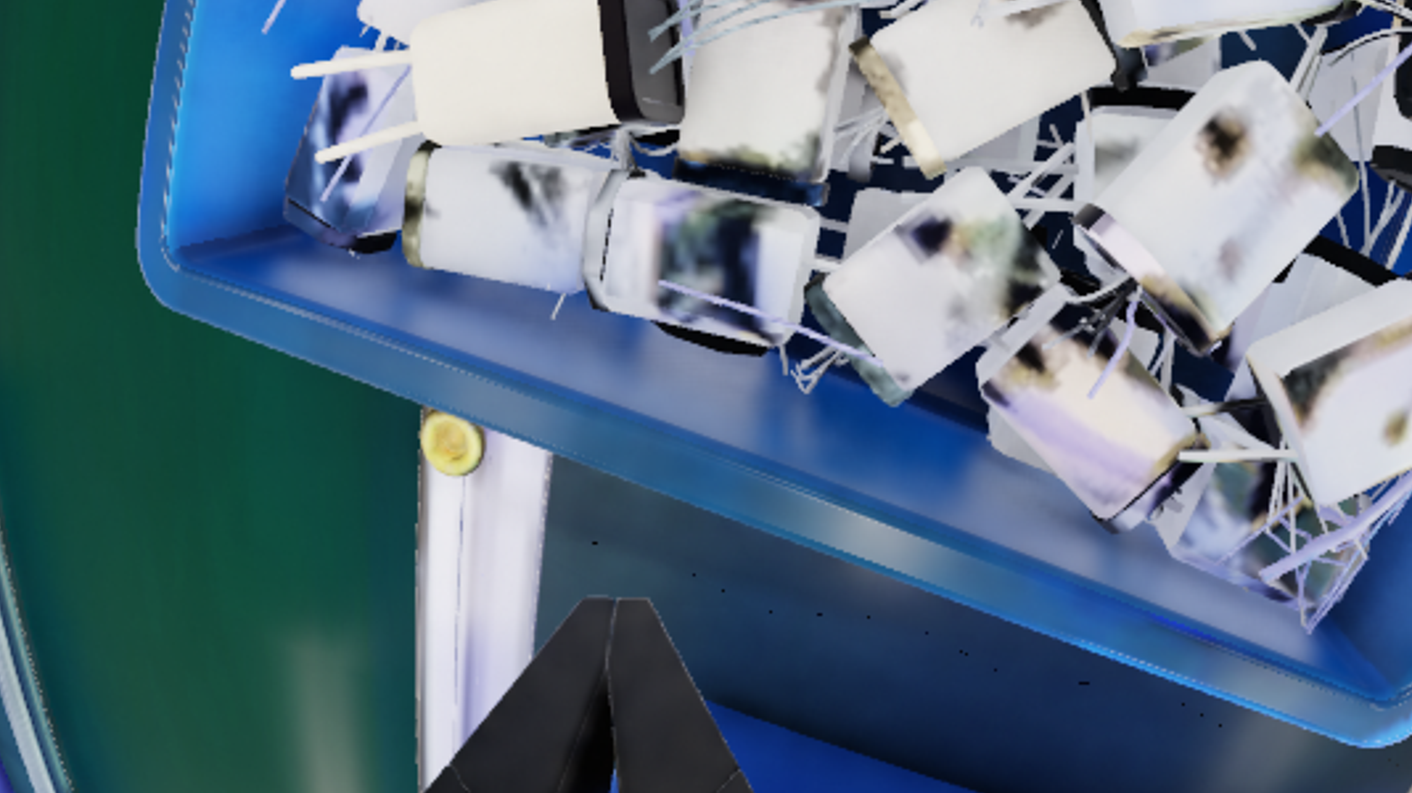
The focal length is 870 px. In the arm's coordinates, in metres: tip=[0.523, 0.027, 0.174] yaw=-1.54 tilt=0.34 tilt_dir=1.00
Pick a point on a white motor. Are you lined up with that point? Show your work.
White motor: pixel (530, 75)
Going straight down, the gripper lands at: (783, 390)
Gap right in the image ≈ -0.030 m
Gap up in the image ≈ 0.072 m
Image right, in the arm's axes = (cos(yaw), sin(yaw)) = (cos(-1.54), sin(-1.54)) = (0.031, -1.000)
Image up, in the arm's axes = (-sin(yaw), cos(yaw)) = (1.000, 0.031)
Move = gap right × image right + gap up × image up = -0.030 × (0.031, -1.000) + 0.072 × (1.000, 0.031) = (0.071, 0.032) m
New position = tip + move = (0.523, 0.027) + (0.071, 0.032) = (0.594, 0.059) m
Length of the move = √(0.071² + 0.032²) = 0.078 m
Lined up (within 0.02 m)? 0.078 ≥ 0.02, so no
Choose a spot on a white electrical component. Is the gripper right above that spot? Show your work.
White electrical component: pixel (1273, 173)
Going straight down, the gripper lands at: (783, 390)
Gap right in the image ≈ 0.088 m
Gap up in the image ≈ 0.062 m
Image right, in the arm's axes = (cos(yaw), sin(yaw)) = (cos(-1.54), sin(-1.54)) = (0.031, -1.000)
Image up, in the arm's axes = (-sin(yaw), cos(yaw)) = (1.000, 0.031)
Move = gap right × image right + gap up × image up = 0.088 × (0.031, -1.000) + 0.062 × (1.000, 0.031) = (0.065, -0.086) m
New position = tip + move = (0.523, 0.027) + (0.065, -0.086) = (0.588, -0.059) m
Length of the move = √(0.065² + (-0.086)²) = 0.108 m
Lined up (within 0.02 m)? 0.108 ≥ 0.02, so no
